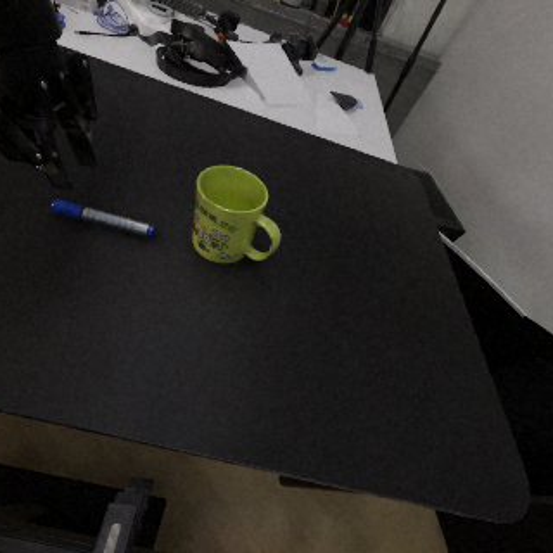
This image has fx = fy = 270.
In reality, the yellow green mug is 0.086 m wide.
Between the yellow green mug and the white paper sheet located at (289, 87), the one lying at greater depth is the white paper sheet.
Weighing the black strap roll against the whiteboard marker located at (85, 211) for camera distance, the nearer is the whiteboard marker.
